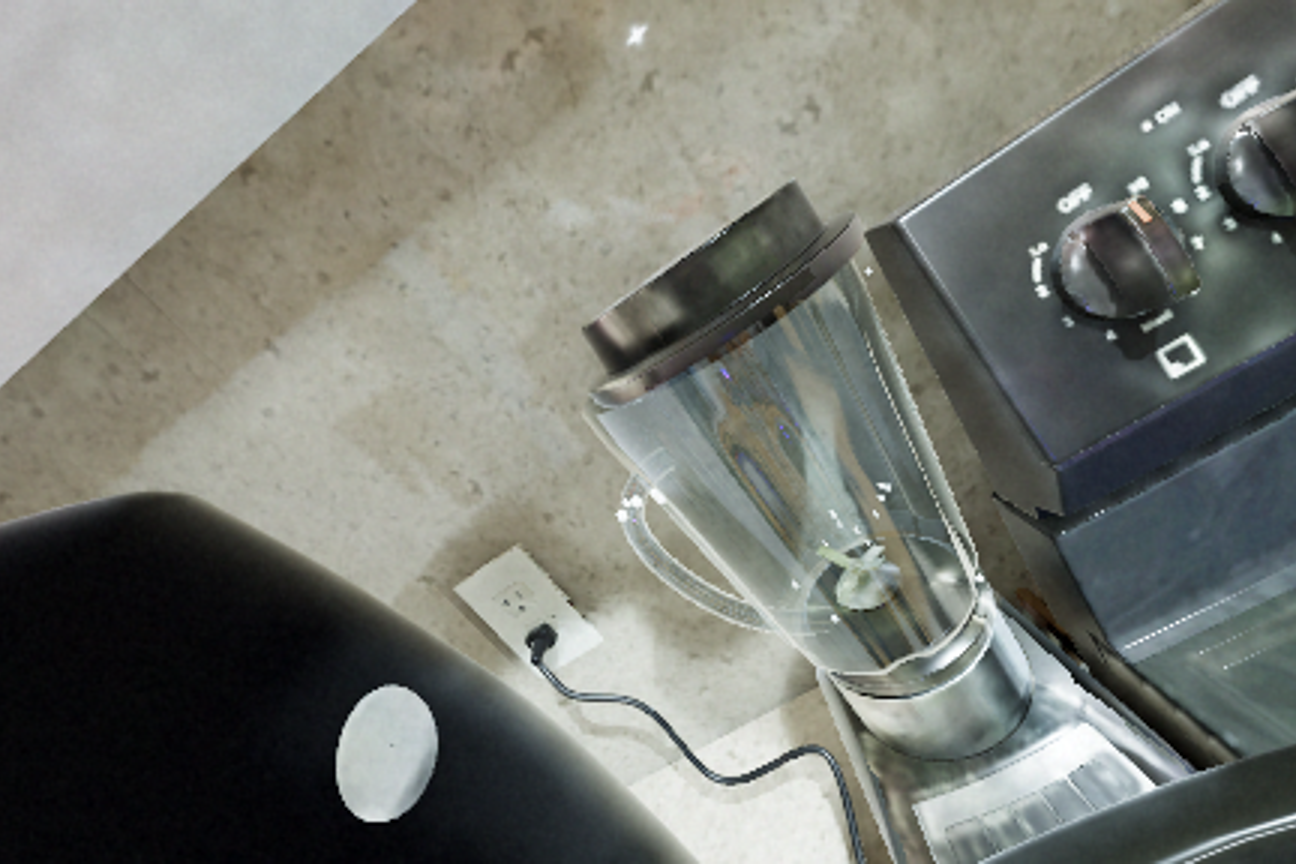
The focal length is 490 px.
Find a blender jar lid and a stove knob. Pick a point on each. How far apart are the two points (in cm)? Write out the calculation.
Blender jar lid: pixel (763, 247), depth ~ 17.9 cm
Stove knob: pixel (1138, 244), depth ~ 19.4 cm
Gap across the image ~ 15.3 cm
Depth gap = 19.4 - 17.9 = 1.5 cm
Straight-line distance = sqrt(gap across the image**2 + depth gap**2) = sqrt(15.3**2 + 1.5**2) = 15.4 cm
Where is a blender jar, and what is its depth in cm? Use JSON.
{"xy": [823, 463], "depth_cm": 18.8}
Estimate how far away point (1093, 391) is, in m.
0.223
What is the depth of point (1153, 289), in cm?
19.9
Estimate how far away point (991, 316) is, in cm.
22.6
